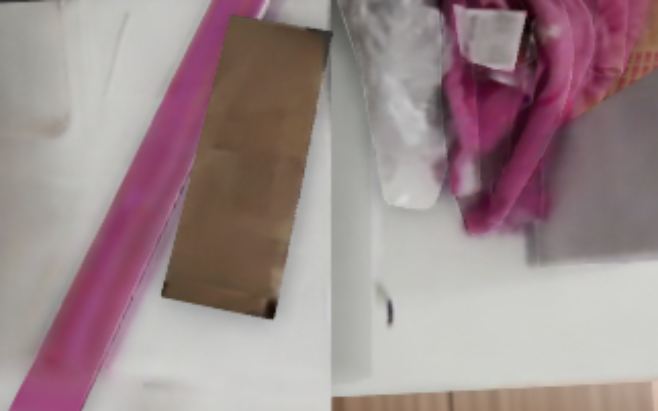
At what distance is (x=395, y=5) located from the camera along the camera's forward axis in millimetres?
277

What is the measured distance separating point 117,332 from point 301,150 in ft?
0.40

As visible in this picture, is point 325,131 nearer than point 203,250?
No

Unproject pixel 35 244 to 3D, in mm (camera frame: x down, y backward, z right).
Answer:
(19, -222, -142)

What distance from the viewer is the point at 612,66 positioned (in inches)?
11.48

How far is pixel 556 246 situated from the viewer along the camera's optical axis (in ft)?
0.89

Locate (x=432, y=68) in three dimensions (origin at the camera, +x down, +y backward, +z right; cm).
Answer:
(-7.3, -27.9, 5.6)

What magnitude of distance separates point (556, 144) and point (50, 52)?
26.5cm

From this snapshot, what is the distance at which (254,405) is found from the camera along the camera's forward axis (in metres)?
0.21

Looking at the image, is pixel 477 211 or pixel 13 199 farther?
pixel 477 211

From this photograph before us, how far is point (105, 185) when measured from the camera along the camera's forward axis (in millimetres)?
229

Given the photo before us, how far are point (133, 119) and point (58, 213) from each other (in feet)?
0.19

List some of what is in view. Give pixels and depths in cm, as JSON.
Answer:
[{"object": "clear plastic bag", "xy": [391, 60], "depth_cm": 27.7}, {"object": "flat white rectangle", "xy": [5, 156], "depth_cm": 22.8}, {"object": "flat brown rectangle", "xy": [266, 174], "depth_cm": 22.5}]

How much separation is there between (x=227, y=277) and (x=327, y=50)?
117 millimetres

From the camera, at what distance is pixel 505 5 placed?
27.3 centimetres

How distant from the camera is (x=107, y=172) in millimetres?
230

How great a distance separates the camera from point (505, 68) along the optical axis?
0.25 meters
